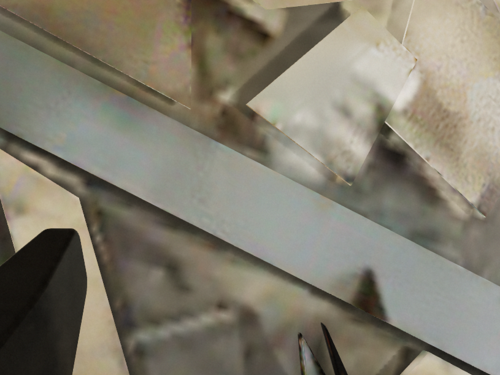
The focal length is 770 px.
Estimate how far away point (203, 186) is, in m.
0.17
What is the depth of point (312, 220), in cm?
18.4
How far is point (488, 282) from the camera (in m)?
0.20
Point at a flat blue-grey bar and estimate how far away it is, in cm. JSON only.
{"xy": [159, 161], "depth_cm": 17.1}
